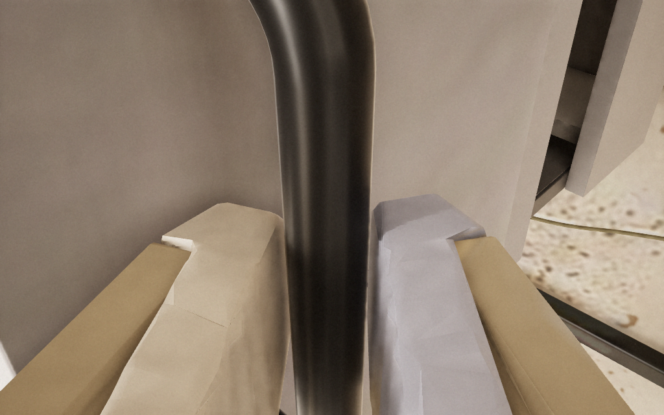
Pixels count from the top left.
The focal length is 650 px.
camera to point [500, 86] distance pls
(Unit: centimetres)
14.5

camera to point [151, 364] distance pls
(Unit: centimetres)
5.0

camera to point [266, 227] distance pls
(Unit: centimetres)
7.0

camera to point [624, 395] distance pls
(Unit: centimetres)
93.2

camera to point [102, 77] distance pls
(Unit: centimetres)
7.1

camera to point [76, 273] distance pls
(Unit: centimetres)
8.0

